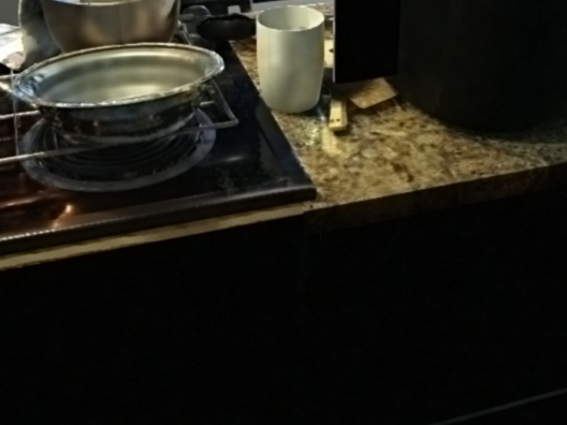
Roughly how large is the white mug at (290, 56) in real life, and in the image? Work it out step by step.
Physical size ≈ 14.7 cm
Edge pixels: (290, 5), (290, 112)
Size in pixels = 112 - 5 = 107 px
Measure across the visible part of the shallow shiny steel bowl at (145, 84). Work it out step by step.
Physical size ≈ 20.5 cm
Edge pixels: (13, 93), (202, 93)
Size in pixels = 202 - 13 = 189 px
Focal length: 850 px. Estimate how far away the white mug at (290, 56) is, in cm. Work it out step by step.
Distance = focal length · physical size / size in pixels = 850 · 14.7 / 107 = 116.8 cm
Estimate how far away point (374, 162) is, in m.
1.032
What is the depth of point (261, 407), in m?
1.107
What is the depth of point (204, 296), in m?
0.999
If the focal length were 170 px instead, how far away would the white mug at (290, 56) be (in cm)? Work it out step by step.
Distance = focal length · physical size / size in pixels = 170 · 14.7 / 107 = 23.4 cm
